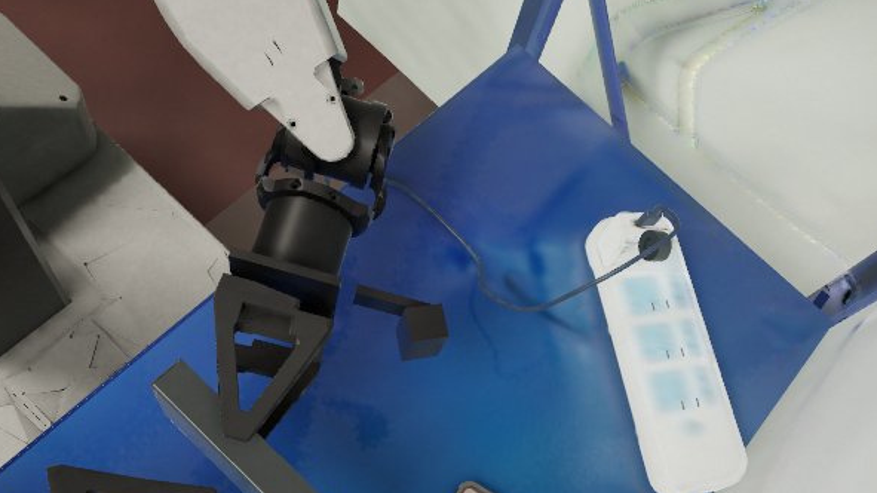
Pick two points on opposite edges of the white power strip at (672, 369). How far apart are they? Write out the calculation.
Actual size ~ 8.0 cm
Opposite edges: (623, 386), (715, 356)
Size in the image = sqrt((715 - 623)**2 + (386 - 356)**2) = 97 px
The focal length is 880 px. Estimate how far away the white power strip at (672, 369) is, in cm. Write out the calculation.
Depth = focal length * actual size / size in the image = 880 * 8.0 / 97 = 72.6 cm
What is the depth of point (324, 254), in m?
0.544
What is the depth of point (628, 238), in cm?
69.2
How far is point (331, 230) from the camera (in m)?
0.552
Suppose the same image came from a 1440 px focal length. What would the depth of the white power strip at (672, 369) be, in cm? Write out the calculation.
Depth = focal length * actual size / size in the image = 1440 * 8.0 / 97 = 118.8 cm
